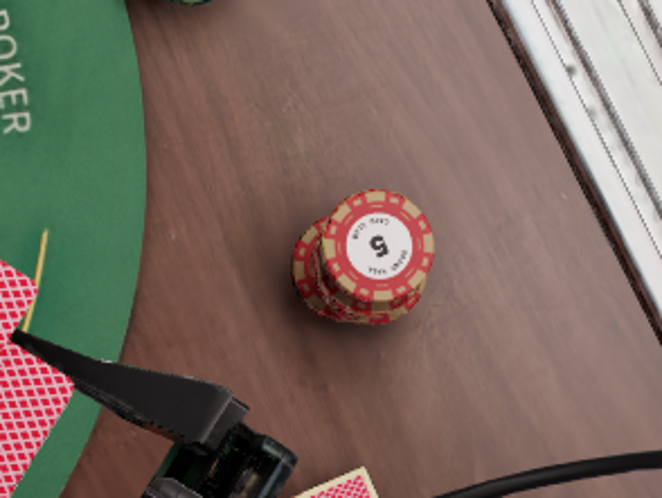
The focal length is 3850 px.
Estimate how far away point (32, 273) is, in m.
1.44
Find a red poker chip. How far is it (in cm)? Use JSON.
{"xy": [392, 235], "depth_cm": 138.6}
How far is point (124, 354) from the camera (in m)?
1.44
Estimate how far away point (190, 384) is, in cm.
120.8
